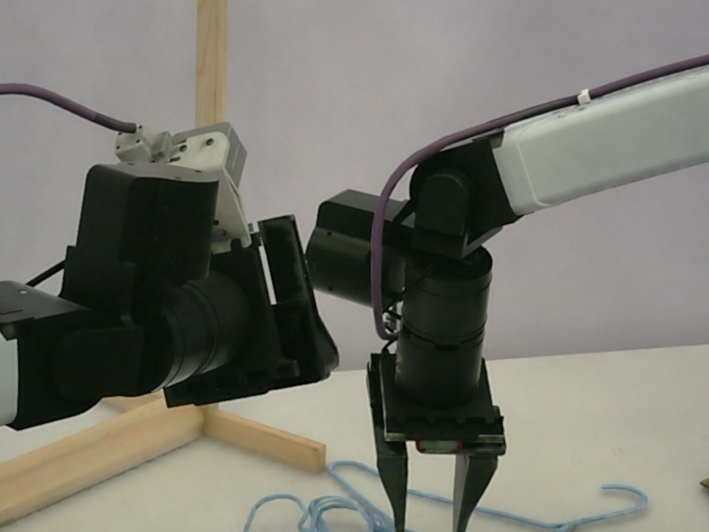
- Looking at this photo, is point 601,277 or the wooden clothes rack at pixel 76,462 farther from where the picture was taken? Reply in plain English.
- Between point 601,277 and the wooden clothes rack at pixel 76,462, the more distant from the lens is point 601,277.
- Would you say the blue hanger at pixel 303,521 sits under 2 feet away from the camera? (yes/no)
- no
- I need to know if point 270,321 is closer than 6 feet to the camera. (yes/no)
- yes
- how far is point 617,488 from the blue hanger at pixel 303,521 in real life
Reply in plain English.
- As the crow flies, the blue hanger at pixel 303,521 to point 617,488 is 1.0 feet.
